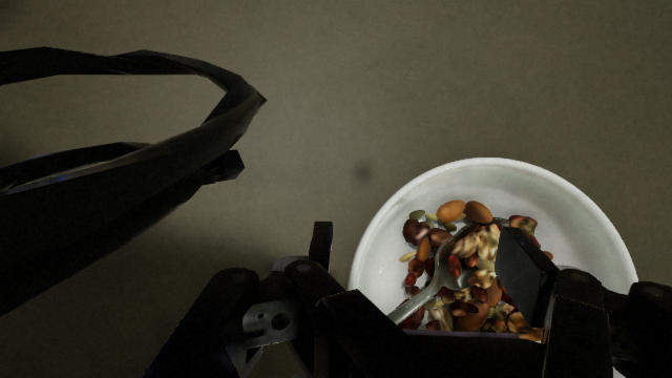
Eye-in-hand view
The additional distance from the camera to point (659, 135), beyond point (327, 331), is 8 inches.
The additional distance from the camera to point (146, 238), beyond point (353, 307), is 7 inches.
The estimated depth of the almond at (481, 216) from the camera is 10 inches.
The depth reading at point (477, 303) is 10 inches.
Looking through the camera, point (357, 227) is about 11 inches away.
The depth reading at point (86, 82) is 11 inches.
